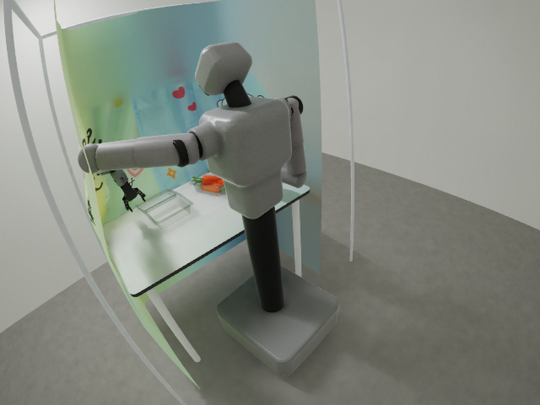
<question>Does the camera see point 267,175 at a greater distance than point 235,336?</question>
<answer>nope</answer>
<question>Tell me the distance between the camera and the clear plastic box near 215,191.</question>
<answer>1398 millimeters</answer>
<question>How much distance separates the camera from point 219,123?</question>
<answer>740 millimeters</answer>
<question>Tell me the distance between point 278,168 and the clear plastic box near 215,191.</question>
<answer>577 millimeters</answer>
<question>What's the straight distance from point 267,175 over to point 264,234?</question>
<answer>252 millimeters</answer>
<question>What's the z-distance of point 278,168 from the camera?</question>
<answer>912 millimeters</answer>
